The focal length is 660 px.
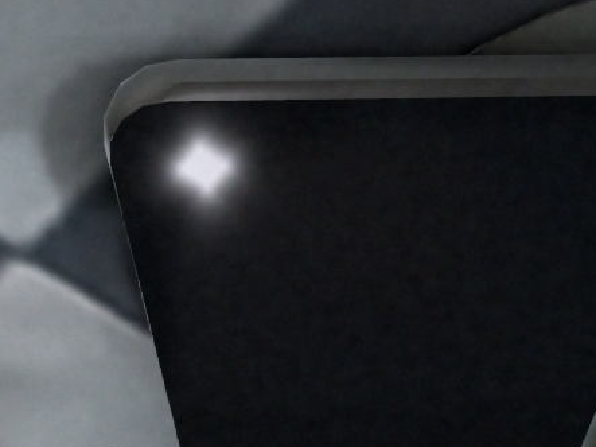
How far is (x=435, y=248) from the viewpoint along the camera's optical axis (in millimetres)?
89

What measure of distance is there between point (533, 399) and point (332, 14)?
0.232 ft

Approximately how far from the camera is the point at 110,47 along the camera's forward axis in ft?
0.28

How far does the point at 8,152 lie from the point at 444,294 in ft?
0.21

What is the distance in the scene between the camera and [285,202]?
0.08m

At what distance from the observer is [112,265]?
10.8 cm

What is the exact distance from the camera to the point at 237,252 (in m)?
0.09

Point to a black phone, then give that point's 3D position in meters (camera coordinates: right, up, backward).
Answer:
(377, 308), at (0.012, -0.012, -0.096)

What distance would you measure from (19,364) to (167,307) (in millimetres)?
44

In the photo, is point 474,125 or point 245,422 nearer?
point 474,125

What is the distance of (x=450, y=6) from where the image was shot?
0.270ft

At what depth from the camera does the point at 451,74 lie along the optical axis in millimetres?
74

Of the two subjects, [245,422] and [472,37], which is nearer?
[472,37]

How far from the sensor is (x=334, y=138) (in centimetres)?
7.8

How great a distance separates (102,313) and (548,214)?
0.244ft

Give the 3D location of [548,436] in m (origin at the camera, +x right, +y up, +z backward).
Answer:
(0.045, -0.038, -0.115)

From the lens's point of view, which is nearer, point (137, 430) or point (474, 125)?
point (474, 125)

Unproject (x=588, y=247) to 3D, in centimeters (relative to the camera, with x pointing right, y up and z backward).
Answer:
(4.0, -0.3, -8.8)
